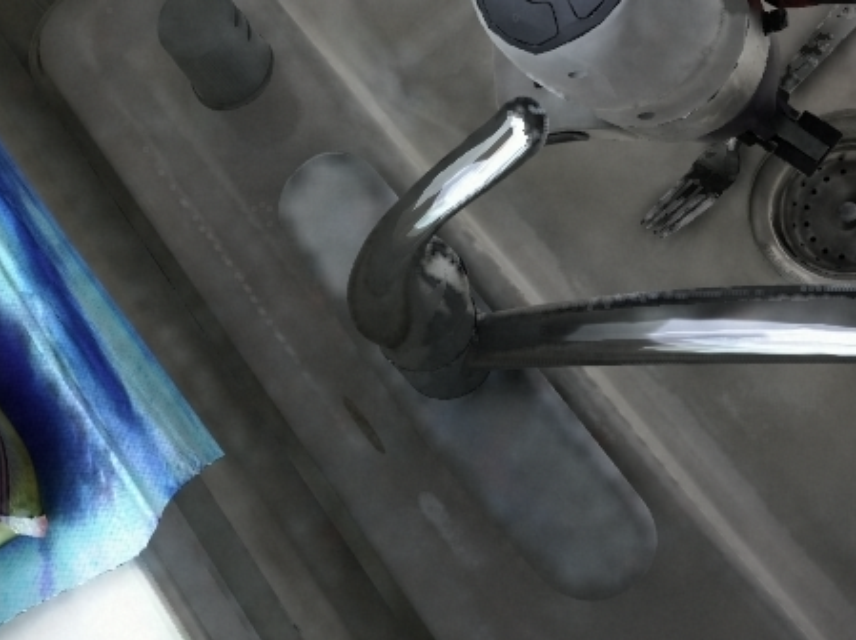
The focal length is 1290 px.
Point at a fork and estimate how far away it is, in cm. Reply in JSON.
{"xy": [710, 166], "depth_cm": 78.5}
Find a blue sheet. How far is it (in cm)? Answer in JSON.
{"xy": [39, 330], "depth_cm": 36.5}
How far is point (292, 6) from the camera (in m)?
0.723
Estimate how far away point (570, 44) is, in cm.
47.3
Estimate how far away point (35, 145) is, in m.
0.705
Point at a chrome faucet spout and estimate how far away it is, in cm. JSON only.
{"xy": [845, 332], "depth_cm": 41.3}
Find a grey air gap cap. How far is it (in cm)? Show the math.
Pixel: (224, 71)
Edges: (181, 69), (249, 24)
Apparent span = √((249 − 181)² + (69 − 24)²) = 82 px
True span ≈ 4.1 cm
Depth = focal length × true span ÷ apparent span = 1290 × 4.1 ÷ 82 = 64.5 cm
